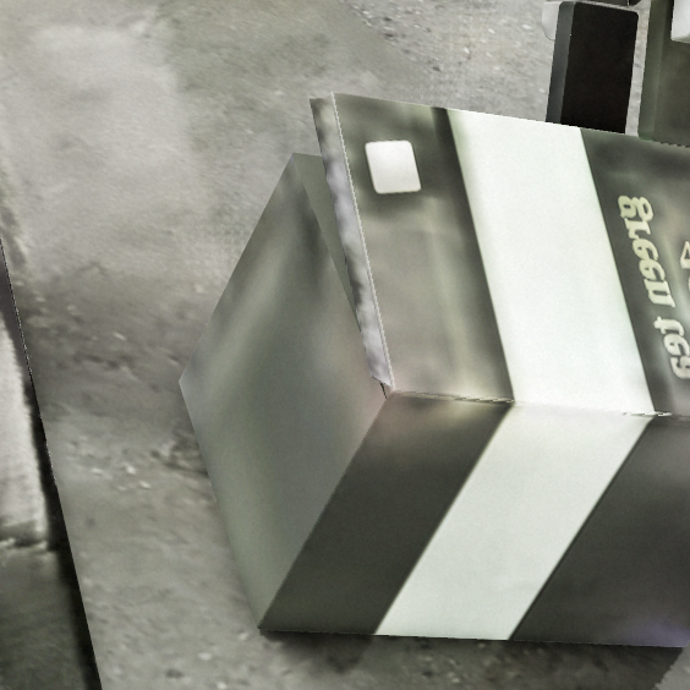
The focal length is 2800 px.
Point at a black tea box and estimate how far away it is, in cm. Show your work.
Position in the image: (487, 310)
Edges: (499, 639), (520, 118)
Span in the image = sqrt((520 - 499)^2 + (639 - 118)^2) = 521 px
Physical span: about 13.5 cm
Distance = focal length * physical span / span in the image = 2800 * 13.5 / 521 = 72.6 cm
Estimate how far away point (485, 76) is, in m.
0.930
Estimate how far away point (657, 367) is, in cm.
68.9
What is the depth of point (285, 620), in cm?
69.7
